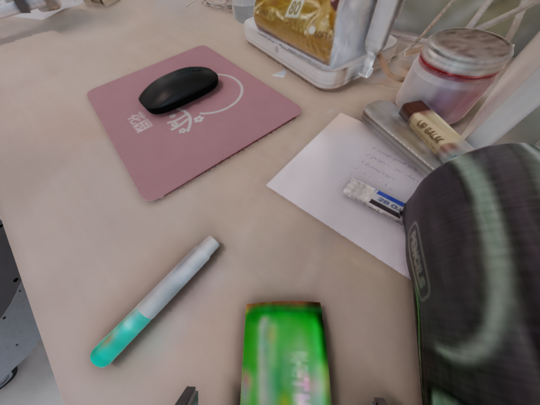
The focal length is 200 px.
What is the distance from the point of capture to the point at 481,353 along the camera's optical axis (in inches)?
2.97

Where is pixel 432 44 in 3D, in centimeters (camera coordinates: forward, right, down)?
(19.3, 15.5, -15.1)

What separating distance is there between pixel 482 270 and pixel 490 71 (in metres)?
0.207

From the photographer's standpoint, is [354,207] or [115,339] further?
[354,207]

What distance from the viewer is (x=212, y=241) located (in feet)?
0.530

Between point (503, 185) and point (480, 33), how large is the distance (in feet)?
0.723

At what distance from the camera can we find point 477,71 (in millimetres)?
179

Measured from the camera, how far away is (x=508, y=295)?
0.073 meters

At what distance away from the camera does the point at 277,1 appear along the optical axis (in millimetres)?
275

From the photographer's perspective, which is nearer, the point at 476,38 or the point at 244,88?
the point at 476,38

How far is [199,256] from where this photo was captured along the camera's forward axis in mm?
155

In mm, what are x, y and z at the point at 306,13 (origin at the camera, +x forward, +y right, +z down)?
(242, 43, -227)

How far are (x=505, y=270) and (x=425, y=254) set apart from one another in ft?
0.118

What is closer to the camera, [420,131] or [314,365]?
[314,365]

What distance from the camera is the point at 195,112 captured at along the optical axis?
266mm

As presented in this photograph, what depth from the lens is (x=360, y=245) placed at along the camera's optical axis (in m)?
0.164

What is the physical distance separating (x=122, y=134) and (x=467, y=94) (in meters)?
0.380

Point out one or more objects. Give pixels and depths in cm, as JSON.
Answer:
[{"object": "jar", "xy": [438, 85], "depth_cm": 19.7}, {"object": "white wifi router", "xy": [340, 77], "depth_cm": 26.0}, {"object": "flat case", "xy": [411, 150], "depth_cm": 19.5}]
